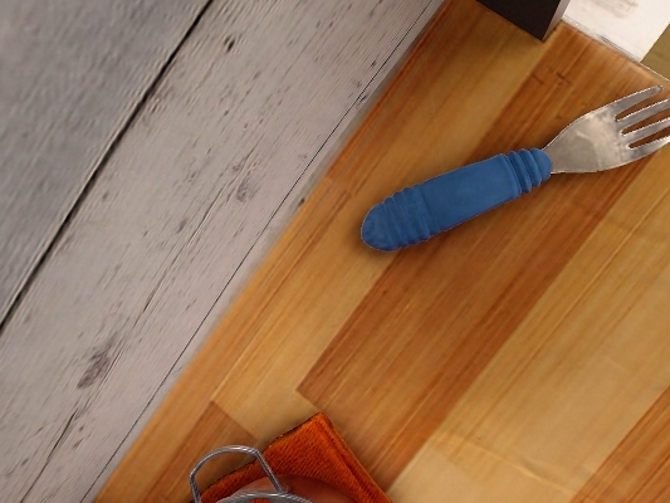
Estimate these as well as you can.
I'd like the distance from the camera to the fork seen at (405, 213). Use cm. Number only. 18.7
Of the spot at pixel (176, 410) and the spot at pixel (519, 445), which one is farther from the camera? spot at pixel (176, 410)
The spot at pixel (283, 342) is how far from the camera? Use cm. Number only. 21.4
Less than 8.5 cm from the camera: is that where the spot at pixel (571, 155) is? no
Where along the depth axis is the spot at pixel (498, 463), counting from the camera? Use cm. Number only. 19.1
From the camera, how far is the spot at pixel (443, 48)? Use cm. Number only. 19.8
What's the range from the camera to the spot at pixel (661, 307)? Use cm. Number only. 17.7
The spot at pixel (176, 410) from the fork seen at (405, 213), distance? Use cm. Number only. 14.7
